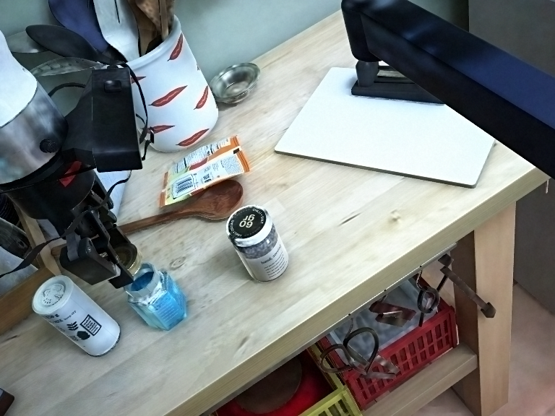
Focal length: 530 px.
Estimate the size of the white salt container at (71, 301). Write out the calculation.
Physical size ≈ 12.0 cm
Edges: (40, 285), (115, 345)
Size in the image = √((115 − 40)² + (345 − 285)²) = 96 px
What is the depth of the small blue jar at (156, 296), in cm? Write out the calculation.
Physical size ≈ 5.7 cm
Edges: (138, 314), (173, 281)
Size in the image = √((173 − 138)² + (314 − 281)²) = 48 px
Depth = focal length × physical size / size in the image = 530 × 5.7 / 48 = 62.9 cm
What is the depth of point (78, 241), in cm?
49.0
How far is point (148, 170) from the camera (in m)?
0.870
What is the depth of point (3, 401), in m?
0.639
